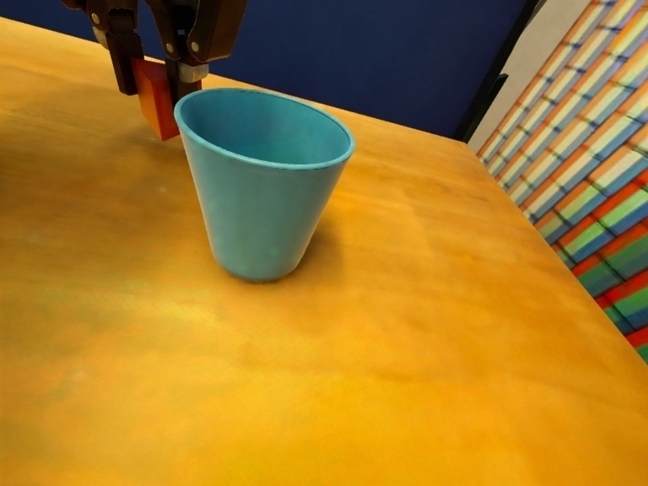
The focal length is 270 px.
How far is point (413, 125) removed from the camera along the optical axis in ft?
1.923

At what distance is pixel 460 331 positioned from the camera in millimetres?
171

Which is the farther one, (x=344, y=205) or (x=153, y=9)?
(x=344, y=205)

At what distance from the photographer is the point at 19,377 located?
0.340 ft

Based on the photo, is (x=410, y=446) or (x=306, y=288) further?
(x=306, y=288)

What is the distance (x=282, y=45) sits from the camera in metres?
0.497

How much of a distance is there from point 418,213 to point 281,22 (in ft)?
1.494

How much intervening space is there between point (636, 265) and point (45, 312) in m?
0.445

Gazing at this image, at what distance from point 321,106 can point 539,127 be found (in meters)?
0.321

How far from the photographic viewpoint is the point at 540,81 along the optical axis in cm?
40.8

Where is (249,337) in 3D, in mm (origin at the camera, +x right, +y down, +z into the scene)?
(-38, 48, 136)

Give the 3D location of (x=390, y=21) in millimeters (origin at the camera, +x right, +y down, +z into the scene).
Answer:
(116, -387, 469)

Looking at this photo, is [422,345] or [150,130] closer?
[422,345]

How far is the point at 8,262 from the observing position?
5.24 inches

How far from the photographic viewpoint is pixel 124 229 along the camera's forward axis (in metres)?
0.163

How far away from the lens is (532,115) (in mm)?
408

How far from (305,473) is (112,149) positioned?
10.08 inches
